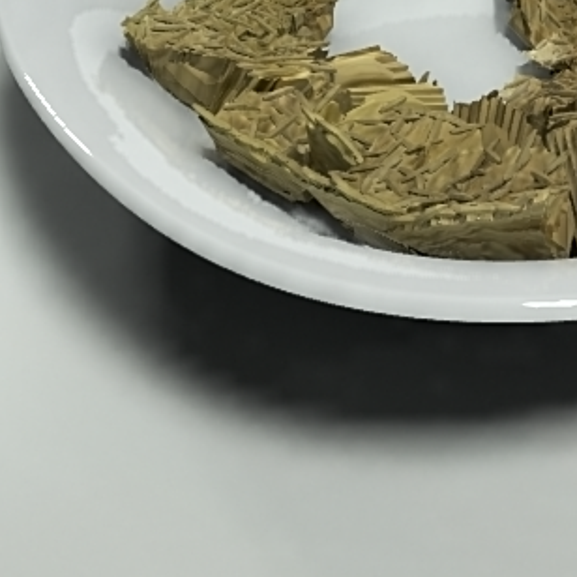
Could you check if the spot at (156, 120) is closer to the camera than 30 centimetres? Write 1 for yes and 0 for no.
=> 1
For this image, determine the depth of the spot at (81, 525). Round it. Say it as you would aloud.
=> Seventeen centimetres
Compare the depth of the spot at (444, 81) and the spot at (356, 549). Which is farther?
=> The spot at (444, 81)
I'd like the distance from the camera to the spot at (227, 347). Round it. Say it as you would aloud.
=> Twenty centimetres
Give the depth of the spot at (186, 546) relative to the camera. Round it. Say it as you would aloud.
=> Seventeen centimetres
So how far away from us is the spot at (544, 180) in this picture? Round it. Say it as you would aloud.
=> Seventeen centimetres
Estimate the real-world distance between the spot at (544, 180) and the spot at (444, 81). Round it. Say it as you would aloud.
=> Nine centimetres
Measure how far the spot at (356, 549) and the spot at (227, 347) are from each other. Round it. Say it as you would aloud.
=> Five centimetres
